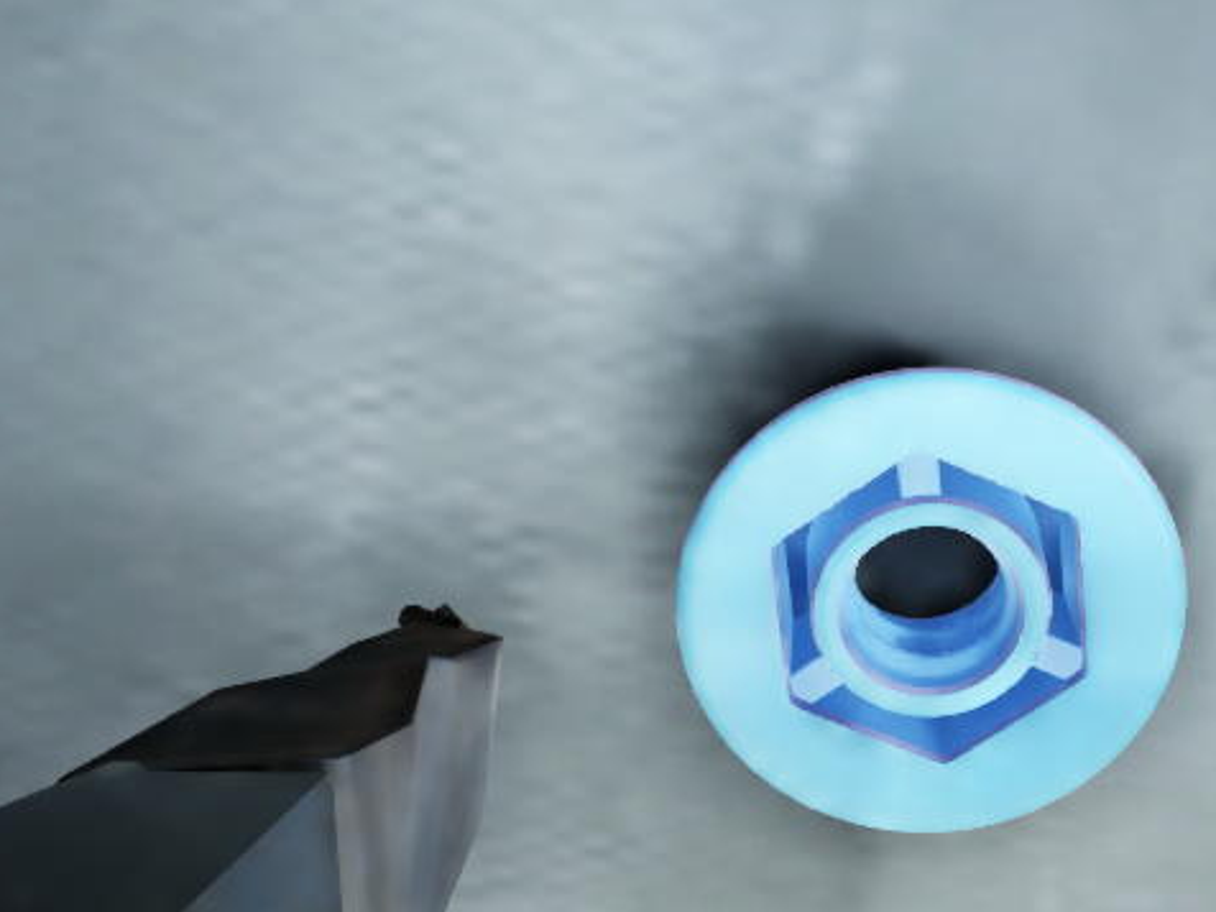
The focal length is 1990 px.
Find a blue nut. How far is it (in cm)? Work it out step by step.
Location: (984, 742)
Edges: (675, 600), (1185, 600)
Span in the image = 1185 − 675 = 510 px
Real span ≈ 3.4 cm
Depth = focal length × real span ÷ span in the image = 1990 × 3.4 ÷ 510 = 13.3 cm
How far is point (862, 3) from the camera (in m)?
0.133
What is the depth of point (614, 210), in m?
0.138
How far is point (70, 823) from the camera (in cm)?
9.0
